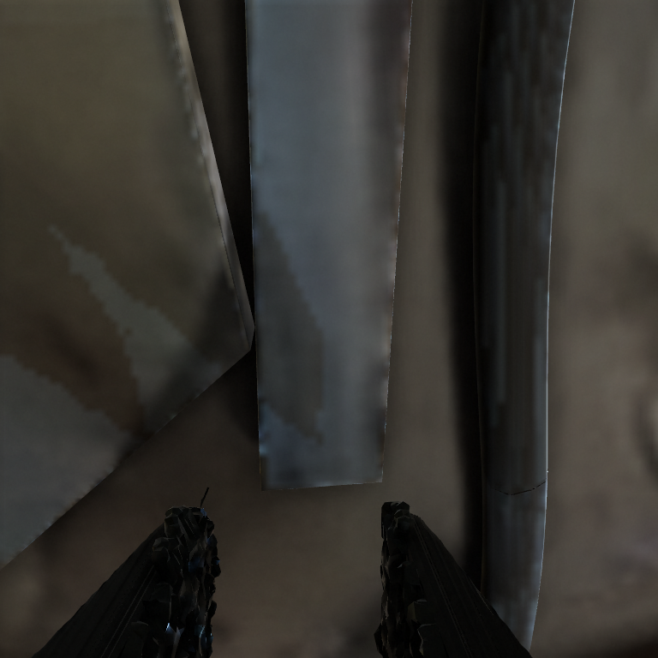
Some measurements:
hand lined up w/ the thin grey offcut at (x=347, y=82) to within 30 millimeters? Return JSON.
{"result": false}
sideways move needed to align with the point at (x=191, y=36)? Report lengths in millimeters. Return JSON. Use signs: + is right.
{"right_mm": -12}
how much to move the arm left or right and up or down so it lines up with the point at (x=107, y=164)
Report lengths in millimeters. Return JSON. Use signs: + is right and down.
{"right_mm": -21, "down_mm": -46}
